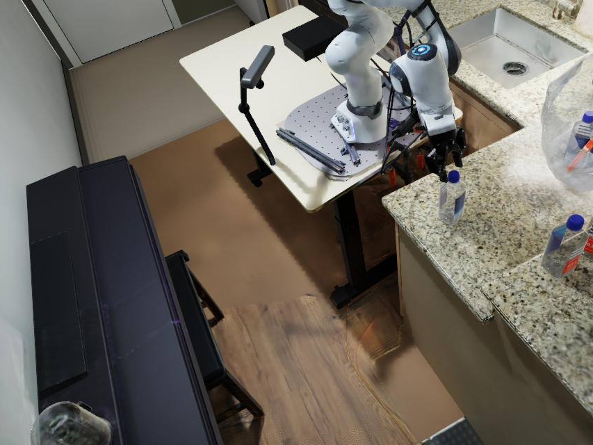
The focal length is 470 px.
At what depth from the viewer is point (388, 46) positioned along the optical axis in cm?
224.2

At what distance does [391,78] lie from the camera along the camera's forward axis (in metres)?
1.197

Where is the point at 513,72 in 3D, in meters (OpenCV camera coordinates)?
(0.971, -0.670, 2.044)

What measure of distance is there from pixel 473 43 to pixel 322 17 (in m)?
0.719

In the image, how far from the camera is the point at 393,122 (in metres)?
1.660

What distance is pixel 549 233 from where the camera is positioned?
1266 mm

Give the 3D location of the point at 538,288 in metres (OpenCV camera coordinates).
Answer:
(0.558, 0.153, 1.051)

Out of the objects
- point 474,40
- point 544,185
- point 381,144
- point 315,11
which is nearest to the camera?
point 544,185

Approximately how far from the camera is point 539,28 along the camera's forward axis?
1902 millimetres

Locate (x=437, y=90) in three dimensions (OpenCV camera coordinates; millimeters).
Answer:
(326, -305, 1062)

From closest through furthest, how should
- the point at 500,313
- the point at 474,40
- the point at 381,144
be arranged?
the point at 500,313 → the point at 381,144 → the point at 474,40

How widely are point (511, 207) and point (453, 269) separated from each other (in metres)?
0.282

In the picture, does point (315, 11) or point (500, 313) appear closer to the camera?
point (500, 313)

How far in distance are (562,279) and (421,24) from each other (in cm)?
70.0

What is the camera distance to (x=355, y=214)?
5.931 ft

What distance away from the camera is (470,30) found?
2092mm

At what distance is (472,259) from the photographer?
1.265m

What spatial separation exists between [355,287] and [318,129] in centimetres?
79.7

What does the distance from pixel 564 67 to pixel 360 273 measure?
3.778 feet

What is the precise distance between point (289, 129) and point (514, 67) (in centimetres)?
107.8

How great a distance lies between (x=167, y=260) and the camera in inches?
76.98

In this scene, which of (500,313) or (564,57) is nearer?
(500,313)

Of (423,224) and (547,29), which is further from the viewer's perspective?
(547,29)
